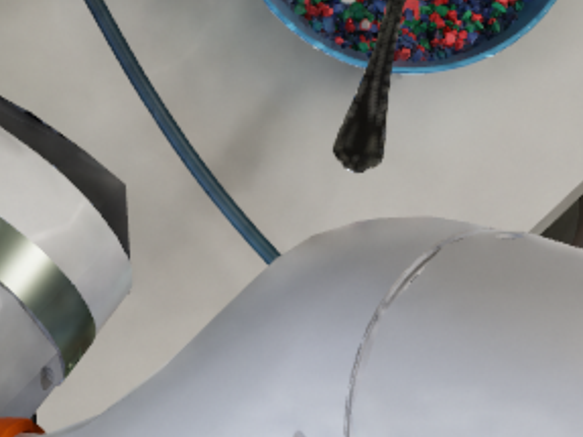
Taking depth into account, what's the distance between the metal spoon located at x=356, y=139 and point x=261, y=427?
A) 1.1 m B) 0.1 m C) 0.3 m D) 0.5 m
D
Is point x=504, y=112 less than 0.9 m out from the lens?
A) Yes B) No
B
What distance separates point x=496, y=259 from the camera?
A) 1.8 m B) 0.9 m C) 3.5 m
B
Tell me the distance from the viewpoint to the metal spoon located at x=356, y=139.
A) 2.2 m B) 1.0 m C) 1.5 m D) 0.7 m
C
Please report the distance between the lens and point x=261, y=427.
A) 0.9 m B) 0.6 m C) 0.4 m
A
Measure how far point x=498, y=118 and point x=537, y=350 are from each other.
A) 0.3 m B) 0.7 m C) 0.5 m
B
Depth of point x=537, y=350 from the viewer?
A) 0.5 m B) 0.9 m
B
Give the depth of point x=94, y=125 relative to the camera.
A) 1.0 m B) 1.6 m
B
